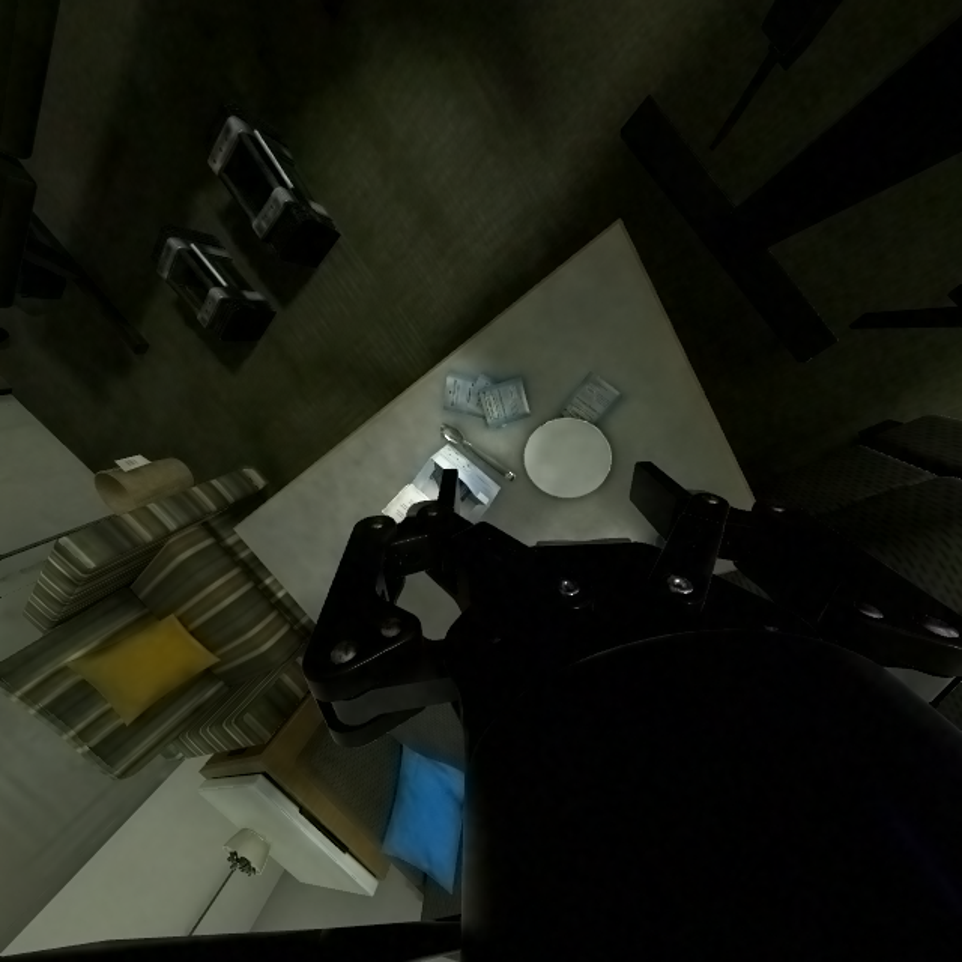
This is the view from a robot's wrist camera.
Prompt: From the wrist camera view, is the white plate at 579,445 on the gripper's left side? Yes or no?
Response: No.

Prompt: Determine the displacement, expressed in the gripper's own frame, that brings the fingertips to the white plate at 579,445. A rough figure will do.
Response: 14 cm to the right; 11 cm down; 34 cm forward.

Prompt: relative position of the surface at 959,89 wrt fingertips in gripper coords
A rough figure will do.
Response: 32 cm to the right; 22 cm up; 18 cm forward.

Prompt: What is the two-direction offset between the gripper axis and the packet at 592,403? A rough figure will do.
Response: 15 cm to the right; 4 cm down.

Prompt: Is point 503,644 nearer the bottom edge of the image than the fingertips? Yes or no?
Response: Yes.

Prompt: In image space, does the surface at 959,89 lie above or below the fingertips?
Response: Above.

